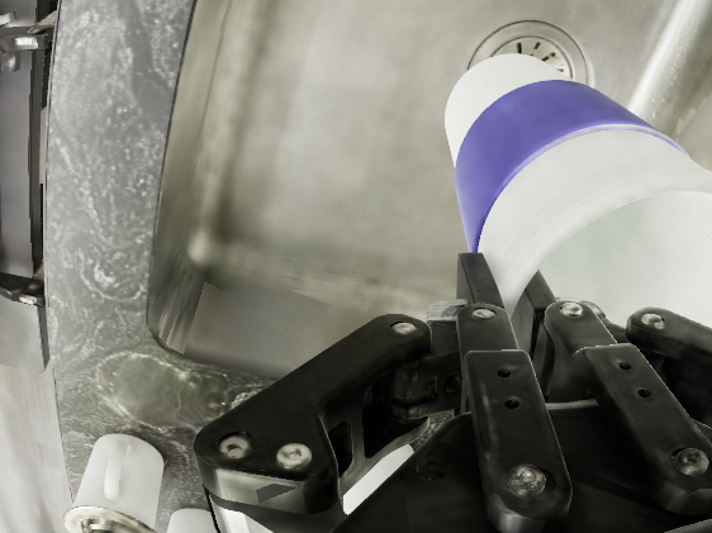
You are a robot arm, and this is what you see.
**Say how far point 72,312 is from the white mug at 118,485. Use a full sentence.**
Measured point to point, point 72,312 and the white mug at 118,485 are 0.155 meters apart.

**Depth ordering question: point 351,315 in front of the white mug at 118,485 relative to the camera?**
no

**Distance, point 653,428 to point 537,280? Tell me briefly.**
The straight-line distance between point 653,428 and point 537,280 is 0.071 meters.

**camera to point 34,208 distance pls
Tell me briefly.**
The z-distance from the camera to point 34,208 is 0.523 meters.

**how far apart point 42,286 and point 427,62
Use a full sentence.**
The vector from point 42,286 to point 427,62 has a length of 0.434 meters.

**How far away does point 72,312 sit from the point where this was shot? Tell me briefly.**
Judging by eye, point 72,312 is 0.432 meters from the camera.

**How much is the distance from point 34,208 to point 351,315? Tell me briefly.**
distance from point 34,208 to point 351,315 is roughly 0.339 meters

